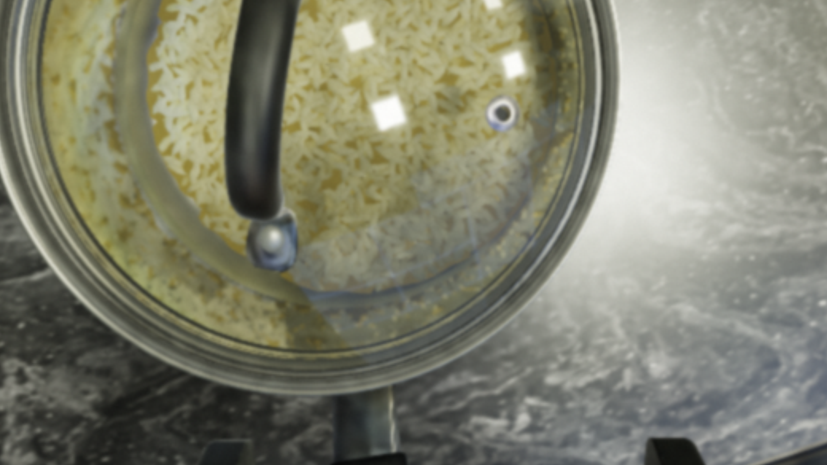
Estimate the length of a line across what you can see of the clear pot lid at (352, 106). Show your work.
Actual span ≈ 16.6 cm
Edges: (6, 106), (602, 106)
Apparent span = 602 − 6 = 596 px
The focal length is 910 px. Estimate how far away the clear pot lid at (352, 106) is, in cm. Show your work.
Distance = focal length × actual span / apparent span = 910 × 16.6 / 596 = 25.3 cm
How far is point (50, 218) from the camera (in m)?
0.26
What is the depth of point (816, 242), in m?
0.35
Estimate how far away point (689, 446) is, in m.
0.13
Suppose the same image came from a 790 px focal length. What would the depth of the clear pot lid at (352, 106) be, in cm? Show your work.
Distance = focal length × actual span / apparent span = 790 × 16.6 / 596 = 22.0 cm
